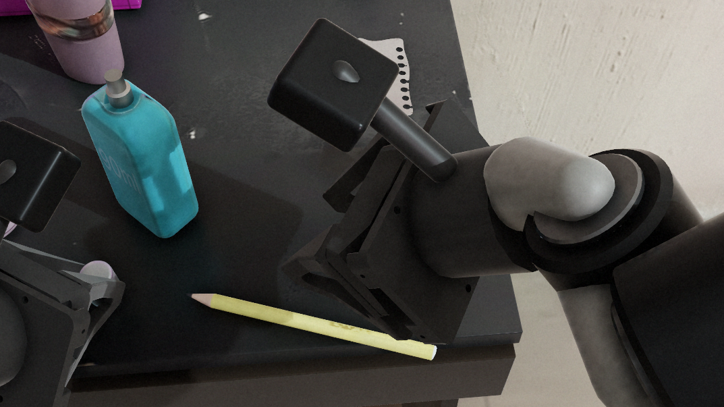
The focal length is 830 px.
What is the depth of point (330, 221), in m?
0.564
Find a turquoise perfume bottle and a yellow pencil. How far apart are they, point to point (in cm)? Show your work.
Turquoise perfume bottle: at (125, 152), depth ≈ 47.8 cm
Yellow pencil: at (330, 326), depth ≈ 50.6 cm
Gap in the image plane ≈ 15.7 cm
Depth gap = 50.6 − 47.8 = 2.8 cm
Distance = √(gap in the image plane² + depth gap²) = √(15.7² + 2.8²) = 15.9 cm
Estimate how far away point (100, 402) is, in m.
0.528
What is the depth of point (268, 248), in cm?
55.1
